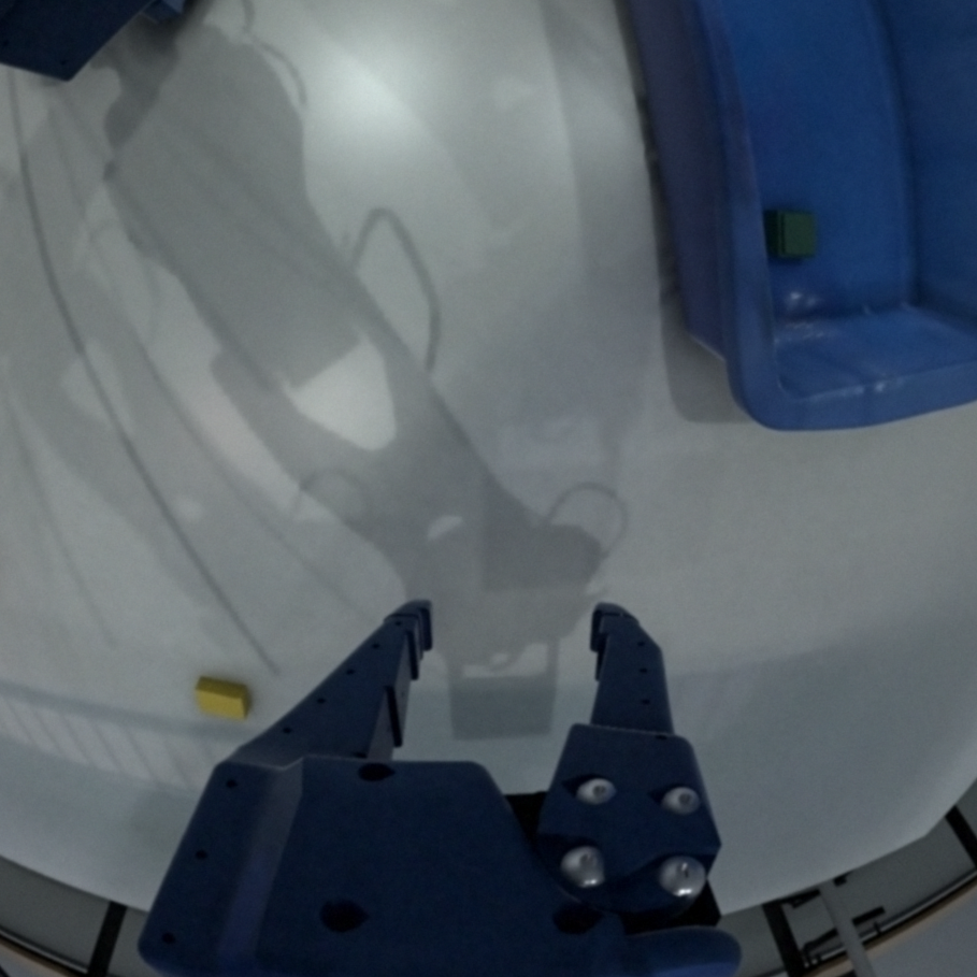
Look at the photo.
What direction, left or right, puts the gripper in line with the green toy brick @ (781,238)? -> right
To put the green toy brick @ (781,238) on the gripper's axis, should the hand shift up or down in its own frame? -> up
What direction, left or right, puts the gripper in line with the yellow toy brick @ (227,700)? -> left
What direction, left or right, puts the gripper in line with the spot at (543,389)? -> right
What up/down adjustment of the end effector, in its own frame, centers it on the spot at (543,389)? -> up 4.4 centimeters
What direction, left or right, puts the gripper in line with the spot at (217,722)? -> left
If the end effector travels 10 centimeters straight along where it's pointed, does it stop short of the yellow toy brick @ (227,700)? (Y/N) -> N
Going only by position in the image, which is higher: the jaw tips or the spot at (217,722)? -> the jaw tips
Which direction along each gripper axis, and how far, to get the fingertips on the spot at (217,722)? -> left 13.8 centimeters; down 12.5 centimeters; forward 7.2 centimeters
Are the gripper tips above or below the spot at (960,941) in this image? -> above
